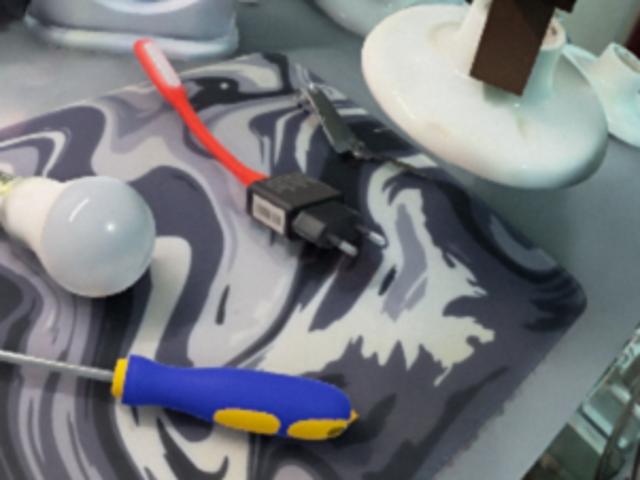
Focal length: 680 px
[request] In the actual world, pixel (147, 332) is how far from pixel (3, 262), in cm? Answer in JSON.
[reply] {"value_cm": 7.8}
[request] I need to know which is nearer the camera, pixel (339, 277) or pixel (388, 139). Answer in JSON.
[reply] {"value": "pixel (339, 277)"}
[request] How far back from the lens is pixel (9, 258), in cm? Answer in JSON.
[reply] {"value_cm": 29.5}
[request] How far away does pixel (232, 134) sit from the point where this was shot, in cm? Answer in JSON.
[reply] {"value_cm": 41.4}
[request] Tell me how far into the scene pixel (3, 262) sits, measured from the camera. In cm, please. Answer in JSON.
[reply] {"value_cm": 29.3}
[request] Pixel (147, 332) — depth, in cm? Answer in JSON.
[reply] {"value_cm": 28.9}
